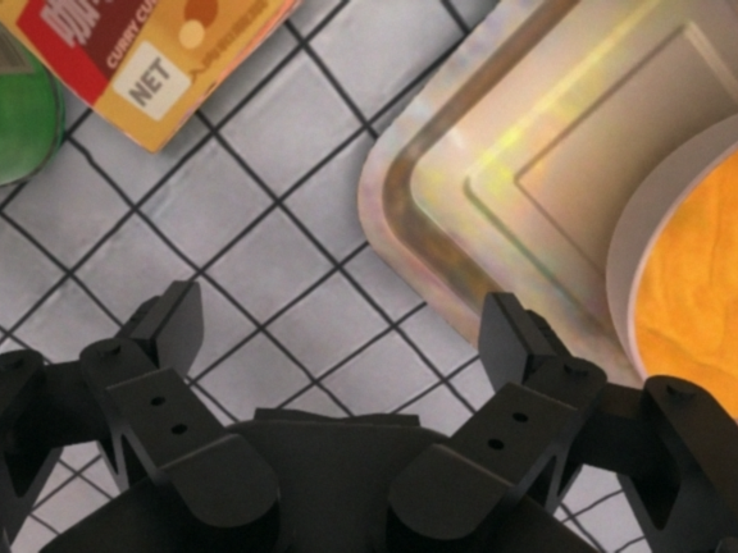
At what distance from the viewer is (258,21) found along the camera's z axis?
15.9 centimetres

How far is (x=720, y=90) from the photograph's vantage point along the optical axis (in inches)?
7.64

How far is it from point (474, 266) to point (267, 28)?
12.1cm

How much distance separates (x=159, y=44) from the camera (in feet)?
0.527

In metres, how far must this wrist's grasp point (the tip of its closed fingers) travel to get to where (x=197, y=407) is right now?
0.080

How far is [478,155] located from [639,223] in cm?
6.2

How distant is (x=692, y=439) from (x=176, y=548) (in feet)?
0.285

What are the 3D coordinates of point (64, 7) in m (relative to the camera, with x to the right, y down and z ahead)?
(-0.098, -0.087, 0.154)

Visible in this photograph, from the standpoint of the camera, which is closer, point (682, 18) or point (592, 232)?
point (682, 18)

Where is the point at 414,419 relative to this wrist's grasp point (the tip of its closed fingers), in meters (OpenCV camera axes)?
(0.018, 0.018, -0.064)

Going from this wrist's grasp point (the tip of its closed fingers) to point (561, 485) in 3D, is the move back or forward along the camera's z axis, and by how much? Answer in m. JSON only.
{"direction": "back", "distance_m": 0.053}

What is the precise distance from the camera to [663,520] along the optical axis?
0.101 m

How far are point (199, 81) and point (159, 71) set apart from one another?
0.044 feet

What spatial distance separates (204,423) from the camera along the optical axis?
8.0 centimetres

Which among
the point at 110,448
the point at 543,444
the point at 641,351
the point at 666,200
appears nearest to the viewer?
the point at 543,444

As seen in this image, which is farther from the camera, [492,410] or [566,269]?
[566,269]

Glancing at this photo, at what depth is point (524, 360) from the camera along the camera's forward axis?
120mm

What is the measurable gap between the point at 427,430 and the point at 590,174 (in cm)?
15.0

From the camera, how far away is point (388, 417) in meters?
0.096

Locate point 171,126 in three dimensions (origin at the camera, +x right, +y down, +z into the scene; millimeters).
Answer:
(-70, -53, 172)

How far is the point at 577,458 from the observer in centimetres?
11.3

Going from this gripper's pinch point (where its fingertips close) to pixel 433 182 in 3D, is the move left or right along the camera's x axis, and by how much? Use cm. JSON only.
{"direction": "right", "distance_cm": 3.4}

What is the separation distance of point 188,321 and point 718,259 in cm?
16.5

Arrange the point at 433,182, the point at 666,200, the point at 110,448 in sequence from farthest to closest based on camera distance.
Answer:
the point at 433,182
the point at 666,200
the point at 110,448

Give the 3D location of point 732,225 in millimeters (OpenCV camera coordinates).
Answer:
(111, -16, 166)

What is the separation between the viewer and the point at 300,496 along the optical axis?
0.076 metres

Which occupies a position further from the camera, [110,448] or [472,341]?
[472,341]
